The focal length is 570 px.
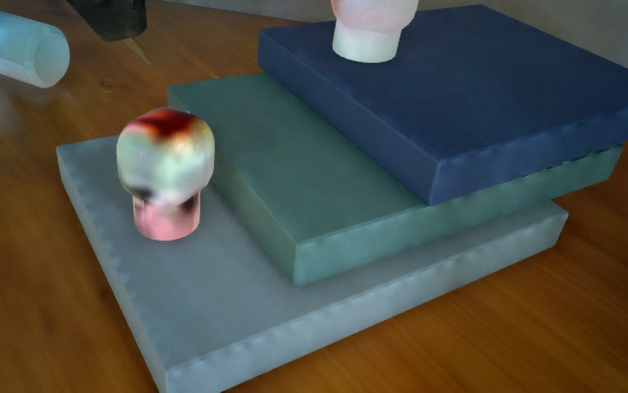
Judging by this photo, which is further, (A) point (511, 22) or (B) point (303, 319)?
(A) point (511, 22)

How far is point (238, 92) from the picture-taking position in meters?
0.337

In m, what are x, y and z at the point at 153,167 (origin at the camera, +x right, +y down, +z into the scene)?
(-0.066, -0.012, 0.235)

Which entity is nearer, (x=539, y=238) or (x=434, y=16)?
(x=539, y=238)

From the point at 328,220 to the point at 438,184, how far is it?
0.170ft

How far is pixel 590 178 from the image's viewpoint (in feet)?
1.096

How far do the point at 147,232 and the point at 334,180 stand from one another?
0.089m

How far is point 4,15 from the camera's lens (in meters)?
0.412

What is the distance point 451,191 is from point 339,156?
0.060 meters

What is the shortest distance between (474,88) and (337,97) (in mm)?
77

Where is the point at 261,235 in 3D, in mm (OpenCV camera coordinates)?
(-24, 18, 263)

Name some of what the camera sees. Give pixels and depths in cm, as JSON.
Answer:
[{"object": "pastel tinted bottle", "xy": [43, 58], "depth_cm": 40.1}, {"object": "book", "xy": [220, 317], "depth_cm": 22.9}]

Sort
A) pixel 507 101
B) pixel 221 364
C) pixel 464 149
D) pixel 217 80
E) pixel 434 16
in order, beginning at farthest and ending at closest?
pixel 434 16
pixel 217 80
pixel 507 101
pixel 464 149
pixel 221 364

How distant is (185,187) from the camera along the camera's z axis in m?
0.244

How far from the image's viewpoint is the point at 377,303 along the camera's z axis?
257mm

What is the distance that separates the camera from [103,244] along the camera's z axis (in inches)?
10.17

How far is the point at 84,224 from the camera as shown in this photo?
0.955 ft

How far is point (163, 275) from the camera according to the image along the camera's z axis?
0.245 meters
